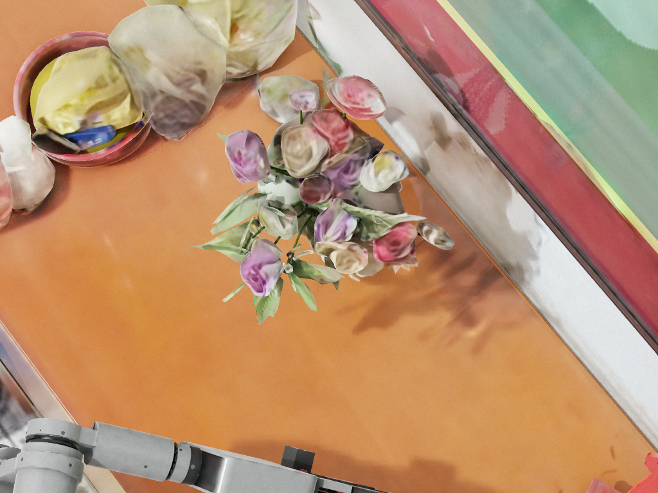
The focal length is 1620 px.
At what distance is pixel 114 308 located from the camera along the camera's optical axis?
2.12 metres

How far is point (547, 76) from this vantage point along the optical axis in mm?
1646

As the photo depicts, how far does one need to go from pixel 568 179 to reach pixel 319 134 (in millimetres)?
283

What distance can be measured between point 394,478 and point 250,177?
48.6cm

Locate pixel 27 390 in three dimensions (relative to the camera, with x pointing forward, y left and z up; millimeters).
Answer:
(2794, 520, -249)

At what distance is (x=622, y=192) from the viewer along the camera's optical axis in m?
1.66

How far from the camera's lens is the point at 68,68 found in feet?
6.88

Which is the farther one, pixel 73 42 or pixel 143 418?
pixel 73 42

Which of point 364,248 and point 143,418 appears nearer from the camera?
point 364,248

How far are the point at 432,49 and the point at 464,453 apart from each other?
550mm

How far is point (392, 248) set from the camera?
1.87 meters

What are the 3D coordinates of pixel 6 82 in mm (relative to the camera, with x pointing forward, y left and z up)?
(2230, 443, 226)

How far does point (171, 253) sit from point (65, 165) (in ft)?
0.63

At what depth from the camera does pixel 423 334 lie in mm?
2140

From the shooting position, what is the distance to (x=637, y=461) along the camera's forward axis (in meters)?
2.10

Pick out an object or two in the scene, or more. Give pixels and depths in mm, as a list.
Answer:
- artificial flower bouquet (344,165): 1846 mm
- plastic bag (141,38): 2090 mm

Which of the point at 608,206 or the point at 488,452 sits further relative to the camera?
the point at 488,452

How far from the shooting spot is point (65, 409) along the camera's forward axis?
207.2 cm
